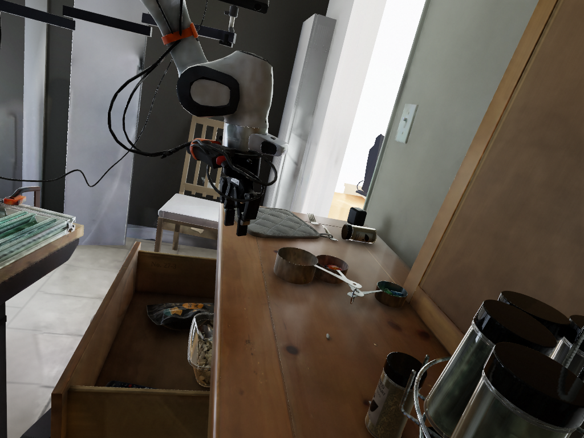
the spice jar @ (368, 232) distance to camera (cm): 105.1
depth at the surface at (90, 105) (cm): 217.6
lens-to-cloth pot holder @ (271, 223) distance (cm): 100.5
the surface at (128, 421) range from camera (cm): 58.9
lens-to-large metal measuring cup @ (292, 258) distance (cm): 80.5
the small metal measuring cup @ (388, 285) distance from viewpoint (cm): 78.5
deeper object, the surface at (206, 426) vs the surface at (21, 314): surface at (21, 314)
